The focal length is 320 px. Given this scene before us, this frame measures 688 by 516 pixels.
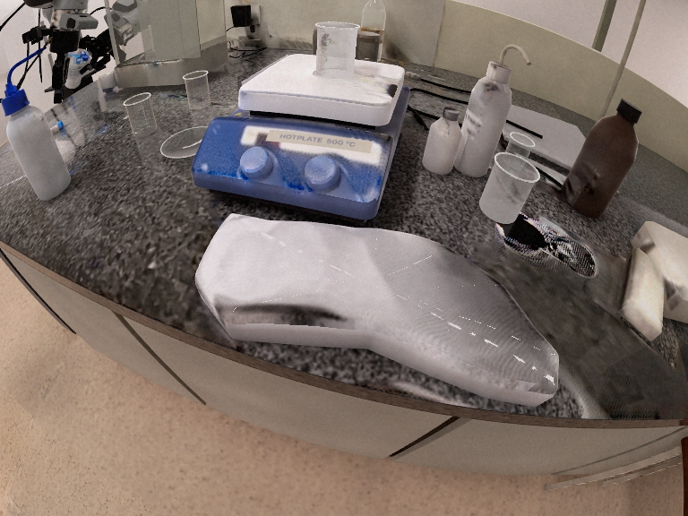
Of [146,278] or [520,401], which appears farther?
[146,278]

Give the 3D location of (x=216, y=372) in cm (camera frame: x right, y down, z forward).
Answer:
(-23.1, 20.6, 53.0)

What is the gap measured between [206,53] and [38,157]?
1.661 ft

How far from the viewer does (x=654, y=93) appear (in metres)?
0.628

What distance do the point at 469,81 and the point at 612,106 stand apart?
21.20 inches

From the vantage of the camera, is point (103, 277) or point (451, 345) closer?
point (451, 345)

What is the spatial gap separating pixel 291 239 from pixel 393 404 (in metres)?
0.172

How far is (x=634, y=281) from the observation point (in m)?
0.288

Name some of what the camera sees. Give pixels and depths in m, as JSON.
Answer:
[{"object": "brown bottle", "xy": [614, 151], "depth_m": 0.325}, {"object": "clear beaker", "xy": [200, 77], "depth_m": 0.509}, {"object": "wash bottle", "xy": [477, 143], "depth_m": 0.401}, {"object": "cream block", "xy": [649, 280], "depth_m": 0.289}, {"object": "blue hotplate stirrer", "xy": [333, 133], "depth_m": 0.330}]

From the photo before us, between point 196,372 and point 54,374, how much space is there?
1.154 m

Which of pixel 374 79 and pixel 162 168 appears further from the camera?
pixel 162 168

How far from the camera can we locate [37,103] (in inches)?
55.13

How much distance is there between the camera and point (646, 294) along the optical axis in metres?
0.274

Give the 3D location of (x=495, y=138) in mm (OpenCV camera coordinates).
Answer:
(209, -165, 392)

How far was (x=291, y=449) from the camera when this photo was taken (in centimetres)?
98.4

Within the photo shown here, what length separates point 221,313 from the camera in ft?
0.813

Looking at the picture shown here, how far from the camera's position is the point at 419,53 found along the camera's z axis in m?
0.847

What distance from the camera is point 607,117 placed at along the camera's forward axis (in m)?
0.330
